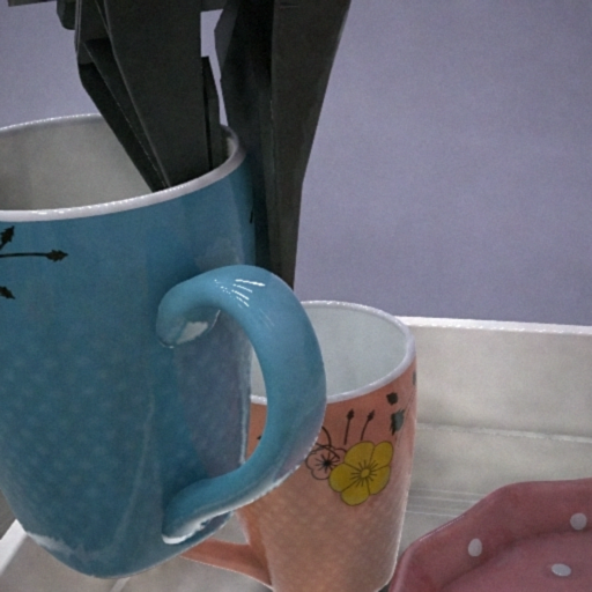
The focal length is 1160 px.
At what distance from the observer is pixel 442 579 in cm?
41.5

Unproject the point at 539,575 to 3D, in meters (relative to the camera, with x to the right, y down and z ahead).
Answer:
(0.088, 0.101, 0.421)

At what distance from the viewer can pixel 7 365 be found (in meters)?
0.263

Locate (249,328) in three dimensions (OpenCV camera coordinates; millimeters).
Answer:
(-10, 7, 236)

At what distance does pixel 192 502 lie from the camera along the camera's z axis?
27.9 centimetres

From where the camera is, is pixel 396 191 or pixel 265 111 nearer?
pixel 265 111

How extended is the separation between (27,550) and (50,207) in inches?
5.01

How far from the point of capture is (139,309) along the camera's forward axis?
0.257 metres

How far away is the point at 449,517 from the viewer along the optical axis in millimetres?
506

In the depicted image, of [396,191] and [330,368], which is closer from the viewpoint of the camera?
[330,368]

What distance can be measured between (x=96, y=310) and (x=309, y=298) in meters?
0.530

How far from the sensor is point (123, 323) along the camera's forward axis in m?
0.256

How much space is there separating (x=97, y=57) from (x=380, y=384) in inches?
6.73

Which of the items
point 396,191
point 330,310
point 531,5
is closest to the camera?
point 330,310

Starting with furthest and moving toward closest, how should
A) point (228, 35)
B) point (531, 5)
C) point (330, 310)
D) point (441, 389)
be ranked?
point (531, 5), point (441, 389), point (330, 310), point (228, 35)

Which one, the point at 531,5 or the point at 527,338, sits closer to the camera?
the point at 527,338

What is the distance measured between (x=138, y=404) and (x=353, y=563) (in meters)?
0.198

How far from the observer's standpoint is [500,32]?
0.638m

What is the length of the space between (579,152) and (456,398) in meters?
0.202

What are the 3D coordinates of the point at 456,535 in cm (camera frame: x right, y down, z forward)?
(5.8, 8.7, 42.0)

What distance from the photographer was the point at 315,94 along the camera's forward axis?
26.4cm

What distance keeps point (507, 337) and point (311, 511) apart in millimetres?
127

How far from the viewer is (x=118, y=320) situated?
256 mm
